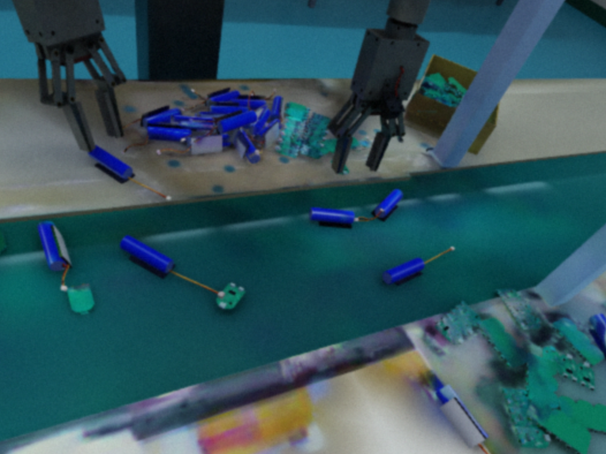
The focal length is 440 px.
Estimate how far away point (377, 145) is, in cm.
72.1
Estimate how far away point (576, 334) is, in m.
0.62
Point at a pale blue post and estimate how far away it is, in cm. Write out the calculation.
Position in the image: (480, 96)
Edge pixels: (503, 26), (534, 46)
Size in the image = √((534 - 503)² + (46 - 26)²) = 37 px
True size ≈ 5.6 cm
Depth = focal length × true size / size in the image = 440 × 5.6 / 37 = 66.6 cm
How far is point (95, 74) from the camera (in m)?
0.57
